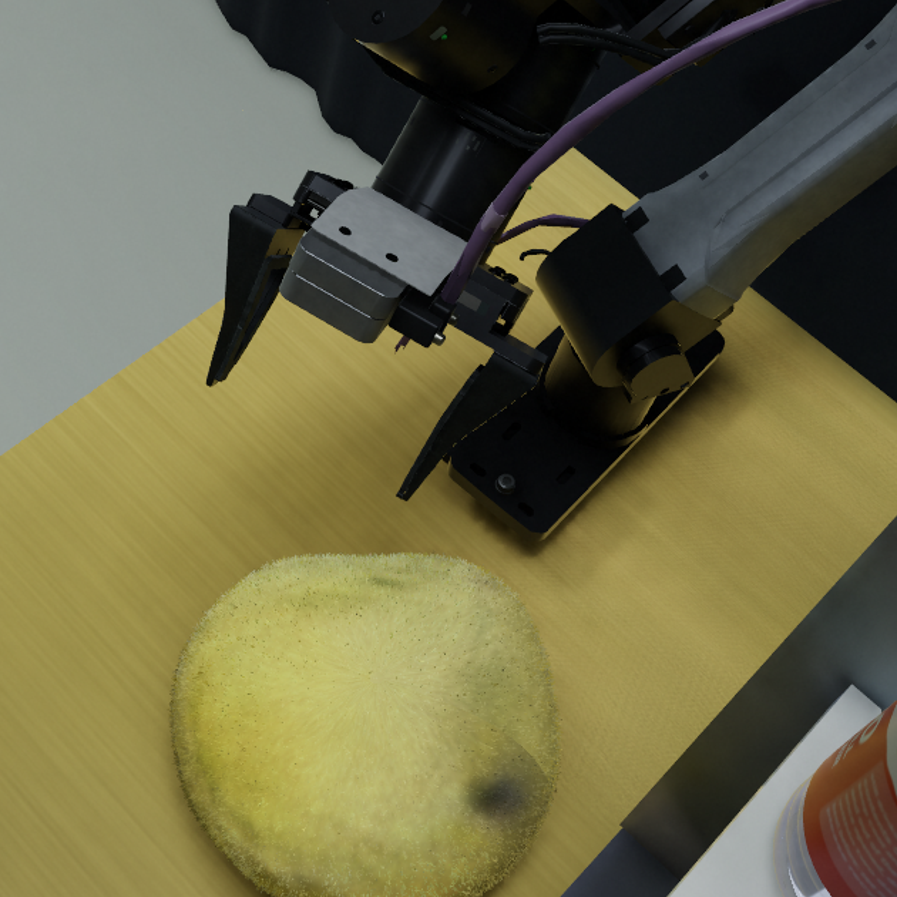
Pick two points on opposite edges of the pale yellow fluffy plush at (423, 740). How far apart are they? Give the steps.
Physical span ≈ 18.7 cm
Edges: (173, 744), (559, 739)
Span in pixels = √((559 - 173)² + (744 - 739)²) = 386 px
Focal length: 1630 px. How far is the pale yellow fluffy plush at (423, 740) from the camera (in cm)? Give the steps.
Depth = focal length × physical span / span in pixels = 1630 × 18.7 / 386 = 79.0 cm
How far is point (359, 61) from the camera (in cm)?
201.8
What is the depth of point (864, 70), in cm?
79.0
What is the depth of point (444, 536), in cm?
94.0
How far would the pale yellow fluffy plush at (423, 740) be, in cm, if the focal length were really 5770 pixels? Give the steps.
Depth = focal length × physical span / span in pixels = 5770 × 18.7 / 386 = 279.5 cm
